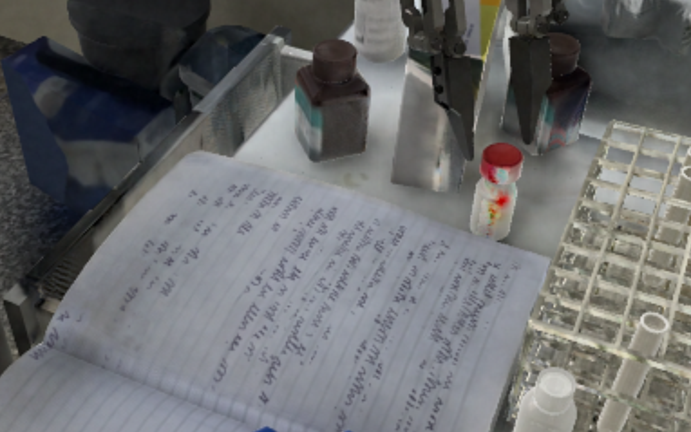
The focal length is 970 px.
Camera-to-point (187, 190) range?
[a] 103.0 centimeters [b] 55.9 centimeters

b

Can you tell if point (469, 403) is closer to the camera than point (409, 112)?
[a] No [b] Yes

b

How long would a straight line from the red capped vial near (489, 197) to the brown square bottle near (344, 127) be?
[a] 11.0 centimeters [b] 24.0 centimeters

a

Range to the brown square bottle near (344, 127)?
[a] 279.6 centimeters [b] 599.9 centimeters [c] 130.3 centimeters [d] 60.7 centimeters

d

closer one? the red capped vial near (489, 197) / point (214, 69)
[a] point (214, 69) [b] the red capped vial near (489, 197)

b

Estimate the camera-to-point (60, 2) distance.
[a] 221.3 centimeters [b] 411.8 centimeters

a

